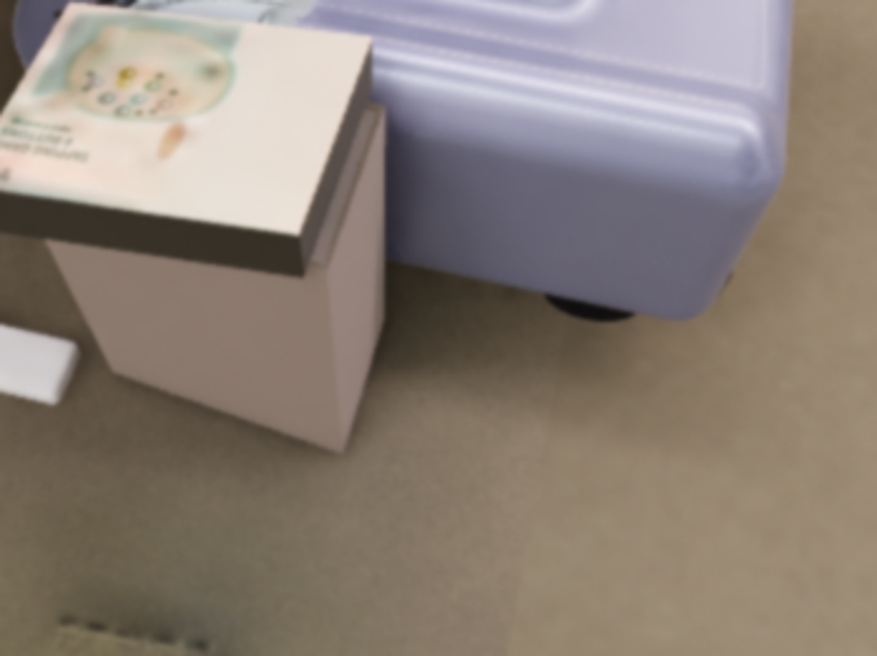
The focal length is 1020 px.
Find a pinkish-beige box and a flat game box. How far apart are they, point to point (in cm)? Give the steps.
Pinkish-beige box: at (162, 338), depth: about 100.1 cm
Flat game box: at (219, 106), depth: about 77.5 cm
Offset across the image: about 21.7 cm
Depth offset = 100.1 - 77.5 = 22.6 cm
Straight-line distance = sqrt(offset across the image^2 + depth offset^2) = sqrt(21.7^2 + 22.6^2) = 31.3 cm
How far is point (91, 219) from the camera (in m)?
0.745
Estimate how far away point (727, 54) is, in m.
0.905
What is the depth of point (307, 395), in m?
0.989
